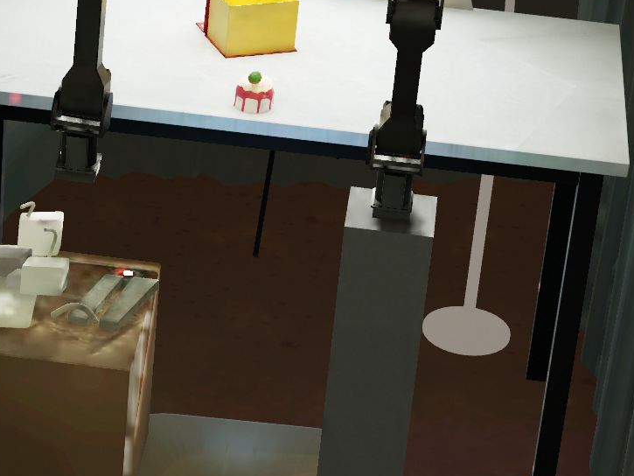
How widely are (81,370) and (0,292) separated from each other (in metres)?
0.21

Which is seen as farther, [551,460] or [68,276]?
[551,460]

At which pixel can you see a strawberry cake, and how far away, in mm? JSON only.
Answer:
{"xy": [251, 90], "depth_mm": 4394}

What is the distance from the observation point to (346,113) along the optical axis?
4.45 metres

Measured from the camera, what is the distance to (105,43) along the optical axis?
4.61m

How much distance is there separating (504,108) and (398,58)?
0.61 metres

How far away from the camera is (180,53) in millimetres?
4597

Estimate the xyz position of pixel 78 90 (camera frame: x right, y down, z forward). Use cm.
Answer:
(-37.2, -23.0, 409.0)

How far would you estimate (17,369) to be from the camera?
4042 mm

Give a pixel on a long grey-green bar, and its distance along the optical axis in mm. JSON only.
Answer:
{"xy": [116, 318], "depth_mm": 4128}

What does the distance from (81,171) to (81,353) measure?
29.0cm

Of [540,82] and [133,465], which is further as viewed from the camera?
[540,82]

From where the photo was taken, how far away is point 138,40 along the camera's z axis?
4630 mm

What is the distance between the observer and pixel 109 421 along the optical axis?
4071mm

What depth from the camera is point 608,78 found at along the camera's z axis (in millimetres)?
4676

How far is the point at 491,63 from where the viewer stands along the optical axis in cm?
468.6

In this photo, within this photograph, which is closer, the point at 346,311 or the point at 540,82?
the point at 346,311

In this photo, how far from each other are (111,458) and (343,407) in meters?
0.40

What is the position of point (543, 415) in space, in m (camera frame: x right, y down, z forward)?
(0.402, 0.314, 4.647)
